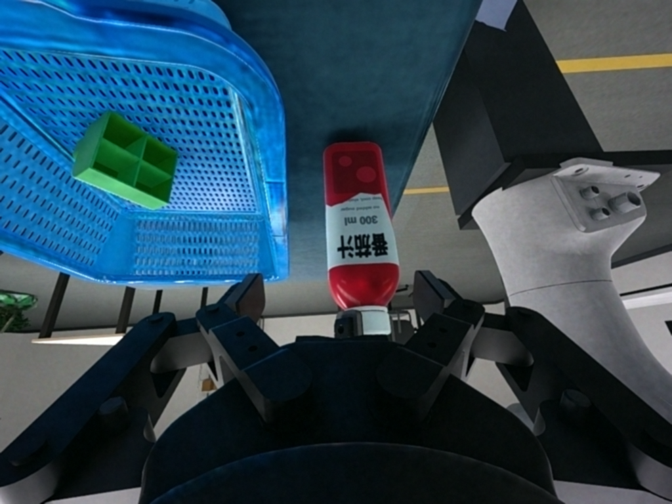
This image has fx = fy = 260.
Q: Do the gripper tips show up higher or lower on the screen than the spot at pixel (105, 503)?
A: higher
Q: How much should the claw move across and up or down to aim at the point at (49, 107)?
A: 9.6 inches left, then 4.5 inches up
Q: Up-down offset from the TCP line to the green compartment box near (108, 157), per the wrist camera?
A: 2.9 inches up
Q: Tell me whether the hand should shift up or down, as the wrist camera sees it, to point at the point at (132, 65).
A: up
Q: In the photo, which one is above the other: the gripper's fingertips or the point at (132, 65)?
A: the point at (132, 65)
